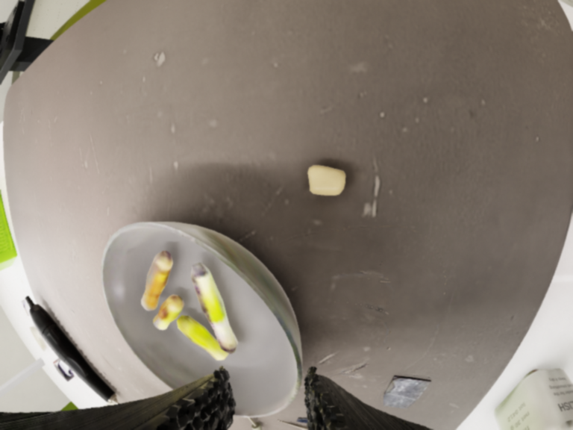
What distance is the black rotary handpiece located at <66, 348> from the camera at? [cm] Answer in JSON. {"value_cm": 19.3}
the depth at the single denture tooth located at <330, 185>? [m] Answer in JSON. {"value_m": 0.073}
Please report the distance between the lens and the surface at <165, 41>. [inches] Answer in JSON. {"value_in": 3.2}
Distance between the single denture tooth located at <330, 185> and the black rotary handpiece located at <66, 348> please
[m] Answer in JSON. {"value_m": 0.345}
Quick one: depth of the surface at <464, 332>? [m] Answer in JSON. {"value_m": 0.076}
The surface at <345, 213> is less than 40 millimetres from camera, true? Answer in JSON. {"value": false}
